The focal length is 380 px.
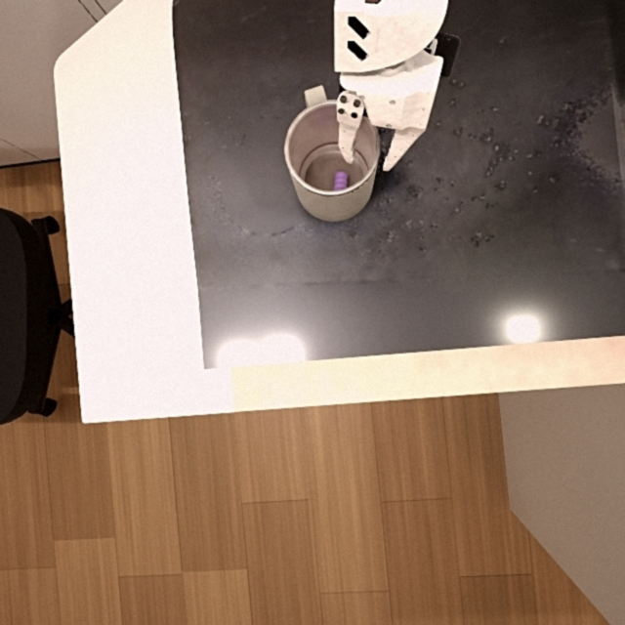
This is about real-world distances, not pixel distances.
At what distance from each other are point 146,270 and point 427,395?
36.6 centimetres

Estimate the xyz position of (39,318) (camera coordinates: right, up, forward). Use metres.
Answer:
(-0.565, -0.013, 0.782)

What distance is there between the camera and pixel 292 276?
44.7cm

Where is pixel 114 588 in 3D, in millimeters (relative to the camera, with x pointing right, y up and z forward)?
(-643, -897, 1229)

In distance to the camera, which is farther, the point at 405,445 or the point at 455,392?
the point at 405,445

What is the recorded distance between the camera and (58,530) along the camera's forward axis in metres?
1.25

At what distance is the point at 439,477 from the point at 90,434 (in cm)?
112.6

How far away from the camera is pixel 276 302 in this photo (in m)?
0.45

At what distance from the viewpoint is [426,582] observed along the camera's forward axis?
1.15m

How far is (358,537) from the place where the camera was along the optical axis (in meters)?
1.17

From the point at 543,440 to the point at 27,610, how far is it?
1.68 metres

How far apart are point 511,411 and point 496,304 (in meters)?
0.78

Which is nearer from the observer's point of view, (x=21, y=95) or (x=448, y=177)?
(x=448, y=177)

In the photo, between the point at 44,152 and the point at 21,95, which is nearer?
the point at 21,95

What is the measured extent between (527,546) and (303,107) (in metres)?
1.33

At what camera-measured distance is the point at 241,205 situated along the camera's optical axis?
1.486ft

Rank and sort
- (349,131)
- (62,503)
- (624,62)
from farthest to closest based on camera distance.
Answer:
(62,503)
(624,62)
(349,131)

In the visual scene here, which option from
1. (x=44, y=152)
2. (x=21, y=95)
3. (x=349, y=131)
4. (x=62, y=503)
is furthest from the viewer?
(x=62, y=503)

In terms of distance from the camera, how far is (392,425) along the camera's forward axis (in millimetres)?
1165

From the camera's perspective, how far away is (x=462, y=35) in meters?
0.43

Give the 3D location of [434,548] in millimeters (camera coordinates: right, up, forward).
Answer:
(370, -718, 1152)

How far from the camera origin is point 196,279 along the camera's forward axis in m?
0.46

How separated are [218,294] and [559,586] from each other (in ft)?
4.47
